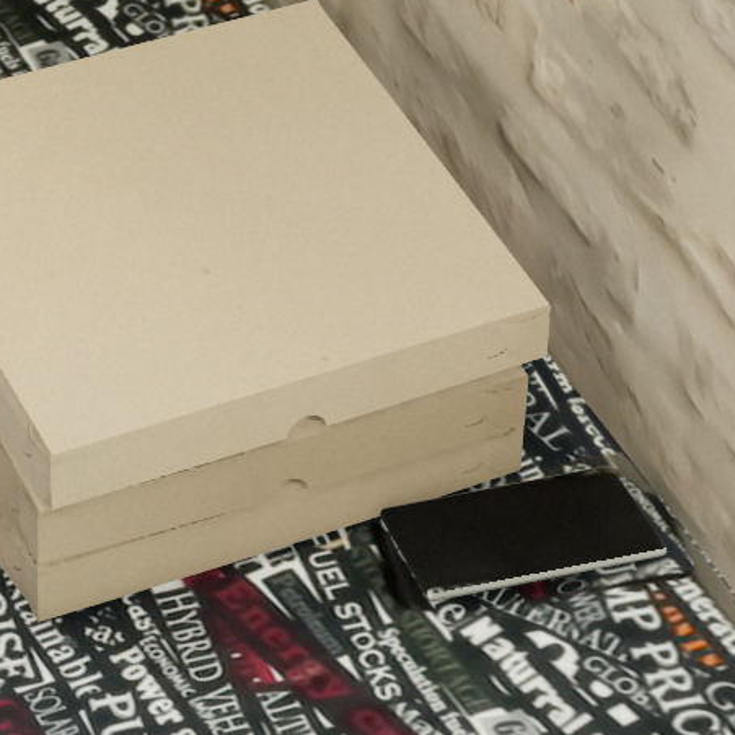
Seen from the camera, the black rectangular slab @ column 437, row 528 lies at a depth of 2.40 meters.
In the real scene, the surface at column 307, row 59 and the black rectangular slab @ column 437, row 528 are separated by 0.34 meters, point to point.
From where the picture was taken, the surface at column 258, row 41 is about 2.54 meters away.
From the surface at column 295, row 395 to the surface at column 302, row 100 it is 0.27 meters.
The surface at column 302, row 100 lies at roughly 2.50 meters from the camera.
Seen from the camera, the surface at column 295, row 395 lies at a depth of 2.31 meters.
